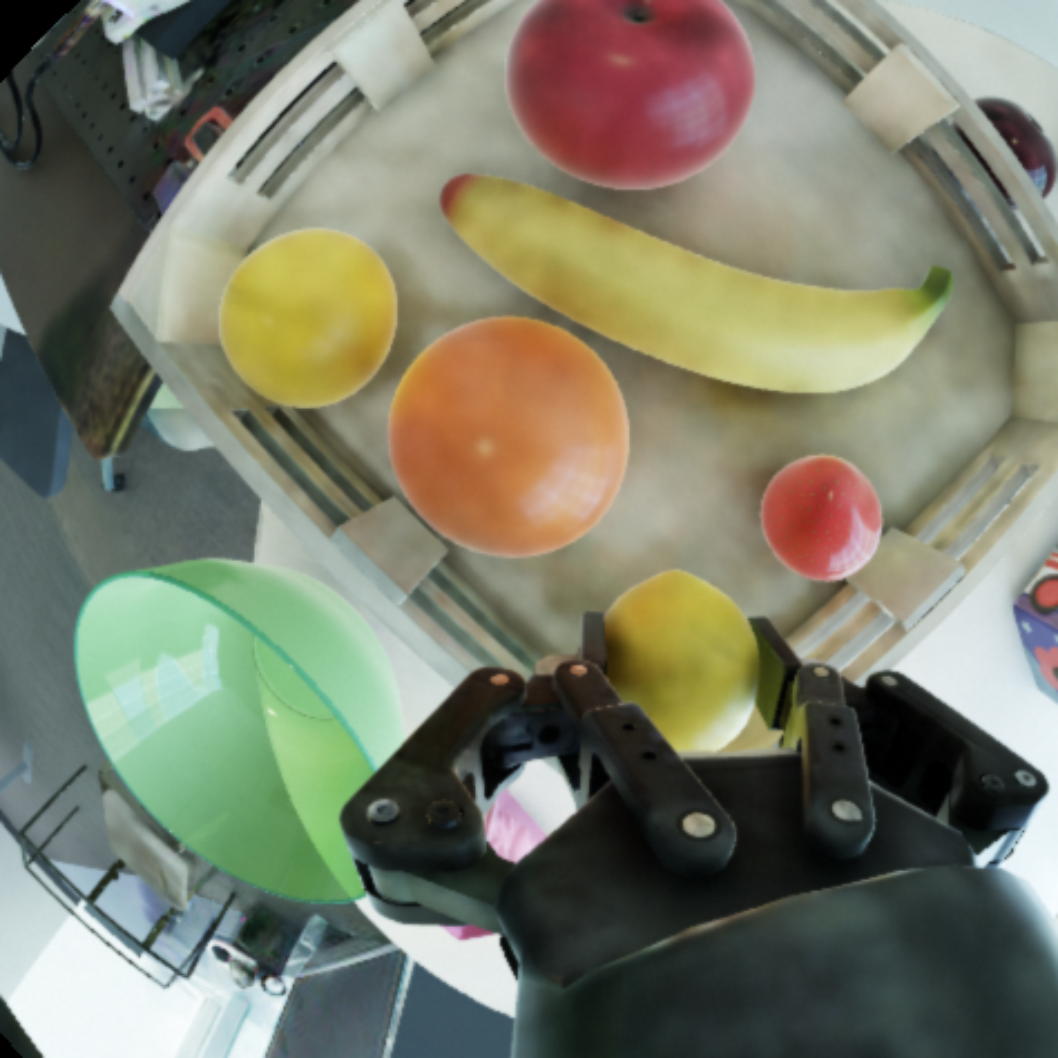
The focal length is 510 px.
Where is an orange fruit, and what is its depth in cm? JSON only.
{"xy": [476, 443], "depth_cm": 11.4}
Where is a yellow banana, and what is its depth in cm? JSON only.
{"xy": [657, 291], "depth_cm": 13.2}
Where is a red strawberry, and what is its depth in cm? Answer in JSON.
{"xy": [831, 512], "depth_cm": 14.5}
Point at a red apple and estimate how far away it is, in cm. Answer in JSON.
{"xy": [650, 50], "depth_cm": 7.9}
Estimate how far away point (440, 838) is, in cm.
6.8
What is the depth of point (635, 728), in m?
0.09
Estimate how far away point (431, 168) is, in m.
0.15
